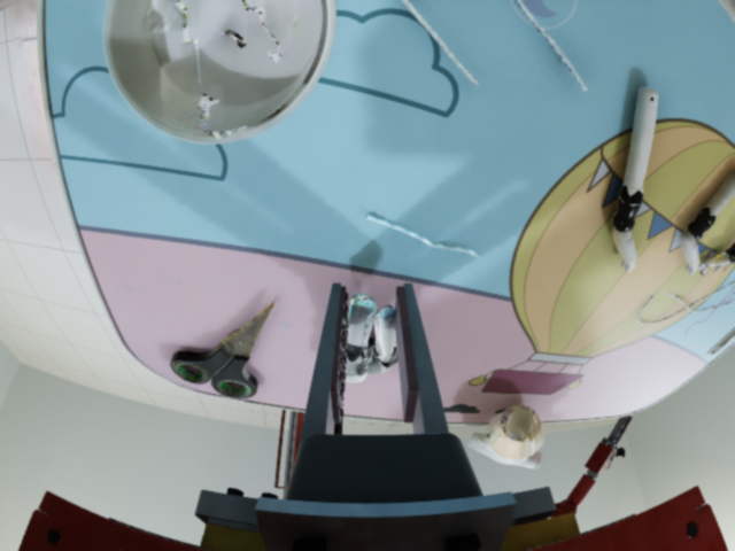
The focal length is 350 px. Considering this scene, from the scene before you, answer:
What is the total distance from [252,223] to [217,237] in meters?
0.018

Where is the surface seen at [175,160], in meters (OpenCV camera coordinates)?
(-0.071, -0.043, 0.110)

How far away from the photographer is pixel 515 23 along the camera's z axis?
78 mm

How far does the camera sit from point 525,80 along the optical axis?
0.300 ft

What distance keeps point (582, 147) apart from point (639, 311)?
145 mm

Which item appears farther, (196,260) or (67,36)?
(196,260)

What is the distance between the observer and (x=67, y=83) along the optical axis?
80 mm

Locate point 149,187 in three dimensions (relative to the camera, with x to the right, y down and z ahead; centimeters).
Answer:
(-8.7, -3.5, 11.7)

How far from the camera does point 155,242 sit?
13.8 centimetres

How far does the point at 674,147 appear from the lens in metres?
0.100

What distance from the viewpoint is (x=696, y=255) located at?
0.418 ft

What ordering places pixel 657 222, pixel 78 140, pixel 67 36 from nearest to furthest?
pixel 67 36 < pixel 78 140 < pixel 657 222

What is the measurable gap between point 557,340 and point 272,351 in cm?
18.0

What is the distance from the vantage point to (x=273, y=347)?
19.7 centimetres

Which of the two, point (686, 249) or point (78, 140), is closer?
point (78, 140)

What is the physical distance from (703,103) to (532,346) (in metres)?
0.170

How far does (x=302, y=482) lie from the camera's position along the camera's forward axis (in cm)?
3.5
